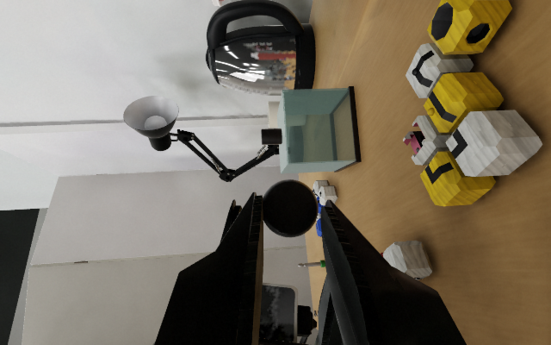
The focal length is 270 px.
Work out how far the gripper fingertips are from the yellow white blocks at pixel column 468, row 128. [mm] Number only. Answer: 113
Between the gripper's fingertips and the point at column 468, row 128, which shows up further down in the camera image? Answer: the gripper's fingertips
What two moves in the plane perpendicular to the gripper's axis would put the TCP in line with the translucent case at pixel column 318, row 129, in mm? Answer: right 52 and down 86
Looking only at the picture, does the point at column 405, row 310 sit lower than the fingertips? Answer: yes
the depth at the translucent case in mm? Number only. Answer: 358
